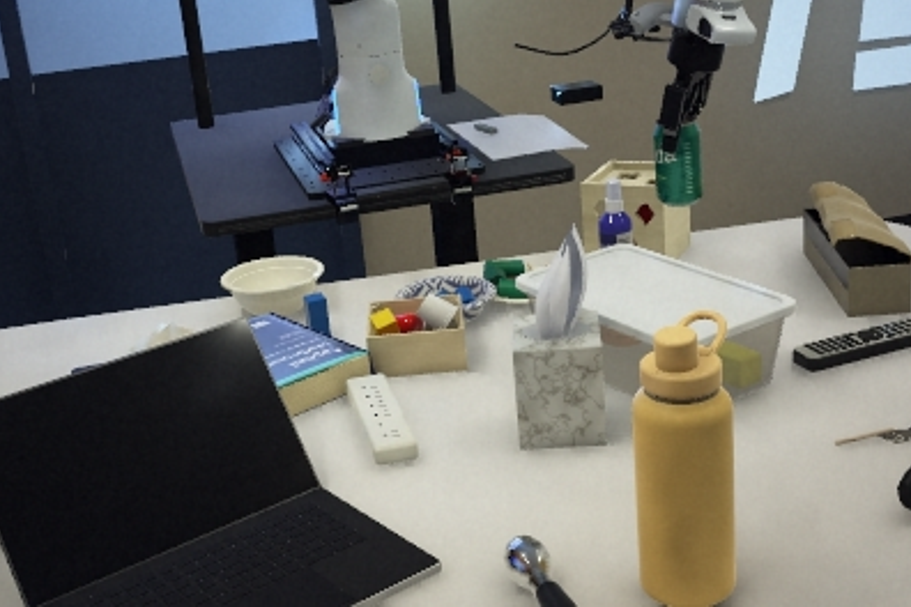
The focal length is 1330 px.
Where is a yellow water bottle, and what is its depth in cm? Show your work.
Location: (689, 417)
Opposite edges: (635, 460), (733, 458)
Size in the image = √((733 - 635)² + (460 - 458)²) = 98 px
Physical size ≈ 8.6 cm
Depth = focal length · physical size / size in the image = 1330 · 8.6 / 98 = 116.7 cm
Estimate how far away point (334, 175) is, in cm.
209.7
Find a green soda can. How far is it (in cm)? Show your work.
Location: (677, 171)
Opposite edges: (655, 162), (701, 160)
Size in the image = √((701 - 655)² + (162 - 160)²) = 46 px
Physical size ≈ 6.3 cm
Depth = focal length · physical size / size in the image = 1330 · 6.3 / 46 = 182.2 cm
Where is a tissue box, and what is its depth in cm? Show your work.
Location: (560, 329)
Opposite edges: (552, 262), (563, 448)
Size in the image = √((563 - 552)² + (448 - 262)²) = 186 px
Physical size ≈ 21.5 cm
Depth = focal length · physical size / size in the image = 1330 · 21.5 / 186 = 153.7 cm
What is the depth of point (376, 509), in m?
1.443
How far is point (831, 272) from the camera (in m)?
1.896
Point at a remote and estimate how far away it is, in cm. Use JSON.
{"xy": [875, 343], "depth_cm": 168.5}
